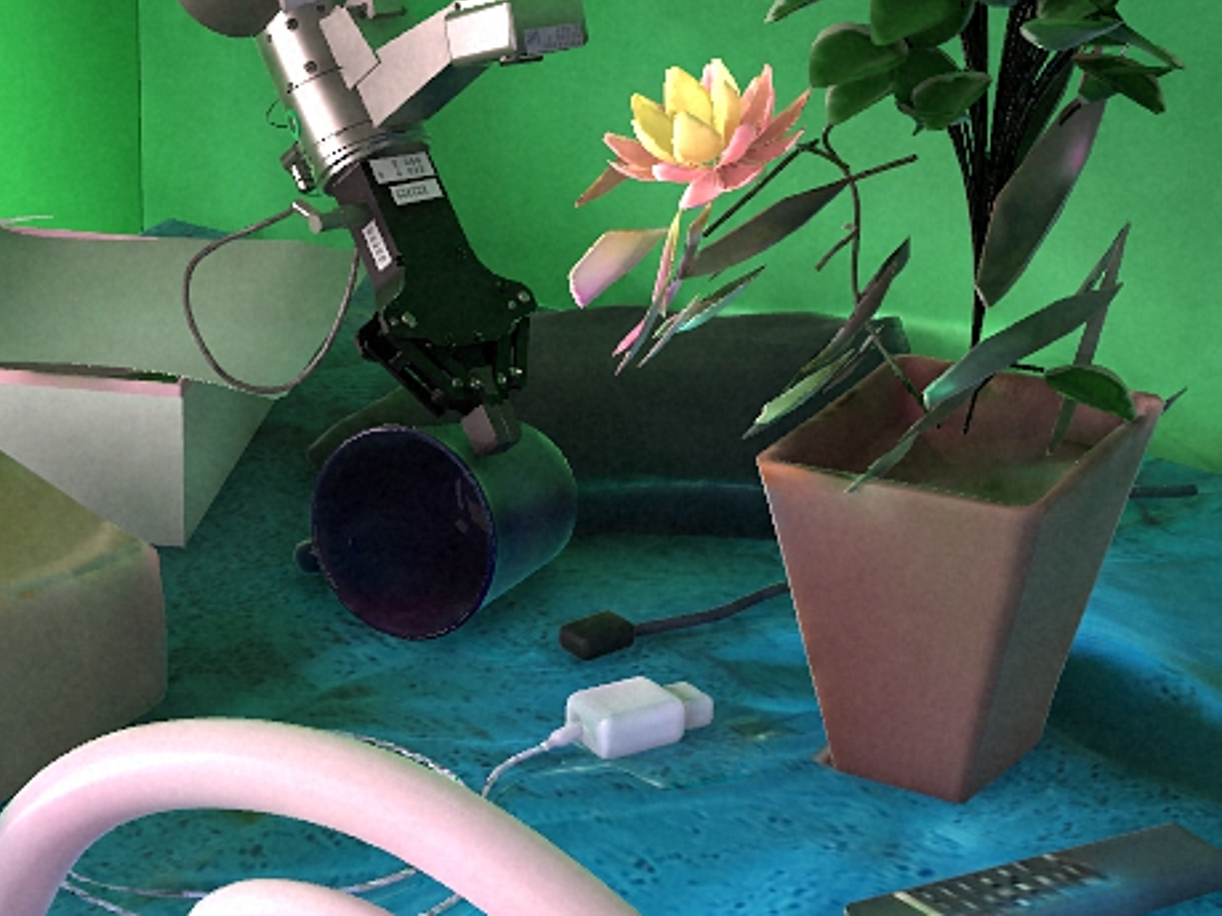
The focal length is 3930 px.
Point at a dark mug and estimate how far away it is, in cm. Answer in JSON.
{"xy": [432, 501], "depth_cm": 186.3}
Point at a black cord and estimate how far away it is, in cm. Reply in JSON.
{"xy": [587, 635], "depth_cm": 176.6}
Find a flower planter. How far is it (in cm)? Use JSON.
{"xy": [898, 597], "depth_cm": 160.6}
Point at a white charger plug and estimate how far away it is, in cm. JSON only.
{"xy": [608, 725], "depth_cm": 166.7}
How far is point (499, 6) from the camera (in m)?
1.697
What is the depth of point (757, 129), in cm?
154.0
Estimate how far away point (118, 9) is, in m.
2.301
